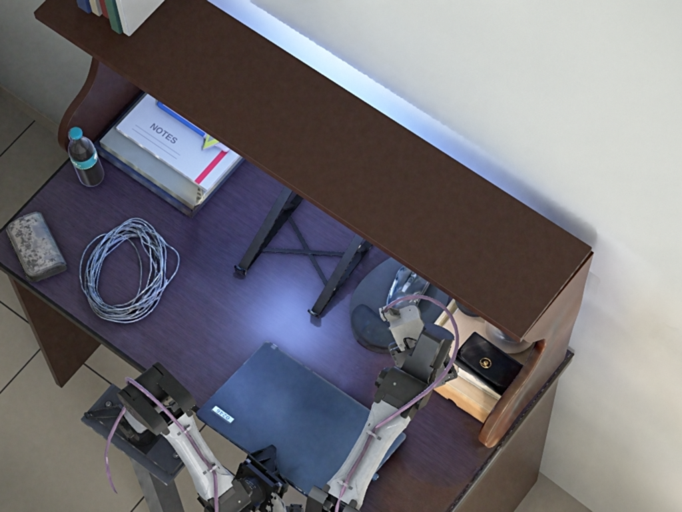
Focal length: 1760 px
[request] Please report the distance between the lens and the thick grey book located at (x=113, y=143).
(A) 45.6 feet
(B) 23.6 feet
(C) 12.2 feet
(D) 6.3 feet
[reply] C
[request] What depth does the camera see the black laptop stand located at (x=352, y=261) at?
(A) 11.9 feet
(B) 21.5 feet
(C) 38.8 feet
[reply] A
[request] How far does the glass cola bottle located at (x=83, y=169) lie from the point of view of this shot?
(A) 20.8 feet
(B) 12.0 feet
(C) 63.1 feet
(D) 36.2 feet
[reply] B
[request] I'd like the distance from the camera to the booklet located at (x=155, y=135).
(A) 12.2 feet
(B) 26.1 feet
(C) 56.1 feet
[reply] A
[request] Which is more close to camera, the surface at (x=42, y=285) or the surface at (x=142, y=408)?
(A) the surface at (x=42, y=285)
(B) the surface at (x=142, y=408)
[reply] B
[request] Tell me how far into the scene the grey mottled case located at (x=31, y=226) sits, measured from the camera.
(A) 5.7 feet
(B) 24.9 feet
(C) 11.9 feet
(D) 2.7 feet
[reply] C
